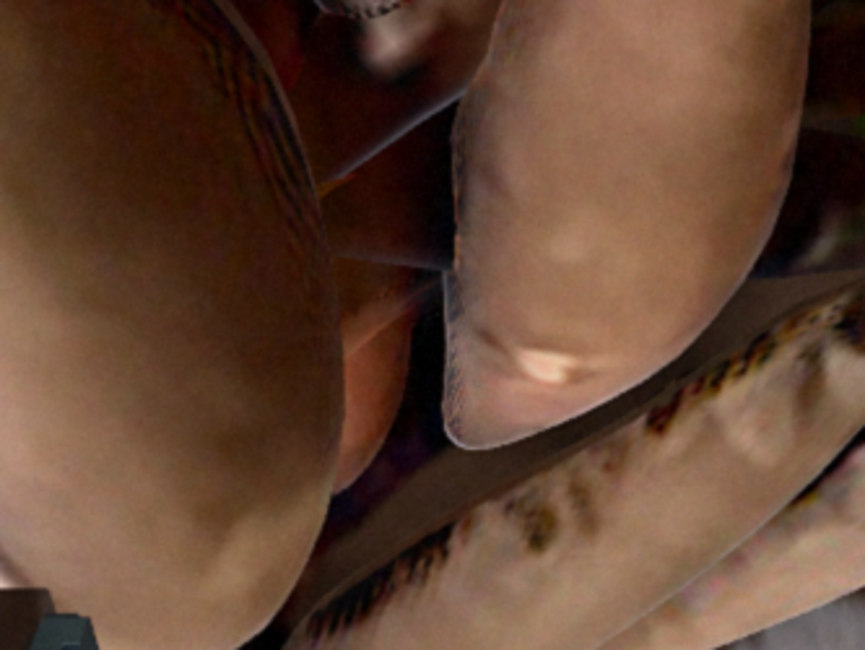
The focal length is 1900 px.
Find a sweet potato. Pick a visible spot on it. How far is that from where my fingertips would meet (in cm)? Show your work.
Where the fingertips would meet: at (697, 601), depth: about 13.9 cm
Sweet potato: at (632, 68), depth: about 17.0 cm
Ahead = object depth - fingertip depth = 17.0 - 13.9 = 3.1 cm
Right of the fingertips: about -0.6 cm
Down from the fingertips: about -4.4 cm
Total distance = sqrt(ahead^2 + right^2 + down^2) = sqrt(3.1^2 + (-0.6)^2 + (-4.4)^2) = 5.4 cm
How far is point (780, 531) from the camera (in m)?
0.235
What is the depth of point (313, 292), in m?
0.170
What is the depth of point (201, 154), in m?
0.154
